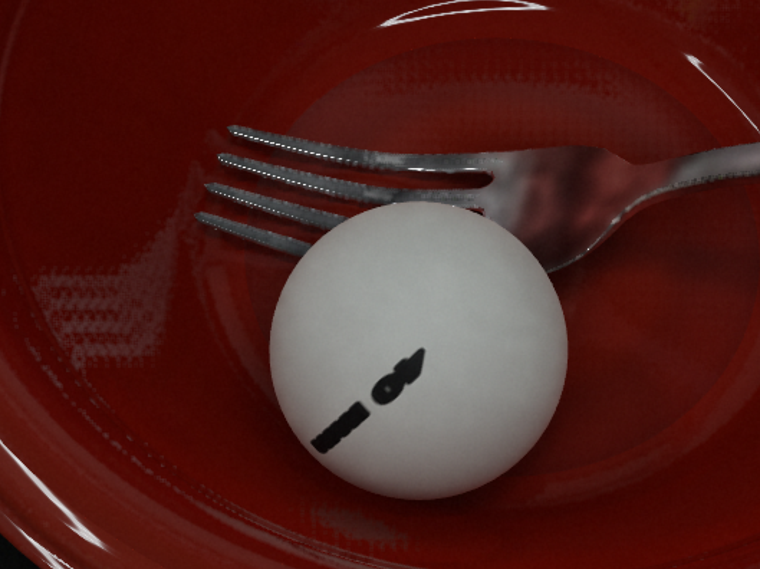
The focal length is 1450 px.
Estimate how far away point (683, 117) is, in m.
0.242
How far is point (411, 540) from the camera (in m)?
0.185
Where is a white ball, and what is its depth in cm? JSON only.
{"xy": [420, 306], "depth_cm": 17.7}
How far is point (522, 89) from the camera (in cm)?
24.3
